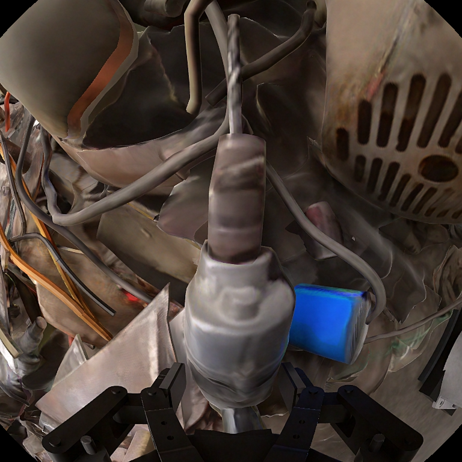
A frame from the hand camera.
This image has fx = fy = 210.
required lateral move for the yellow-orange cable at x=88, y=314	Left.
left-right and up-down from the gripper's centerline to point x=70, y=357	Left by 16.1 centimeters, then down by 2.3 centimeters.
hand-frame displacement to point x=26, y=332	Left by 25.9 centimeters, then down by 2.4 centimeters, then forward by 3.1 centimeters.
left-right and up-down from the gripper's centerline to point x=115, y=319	Left by 11.5 centimeters, then up by 2.0 centimeters.
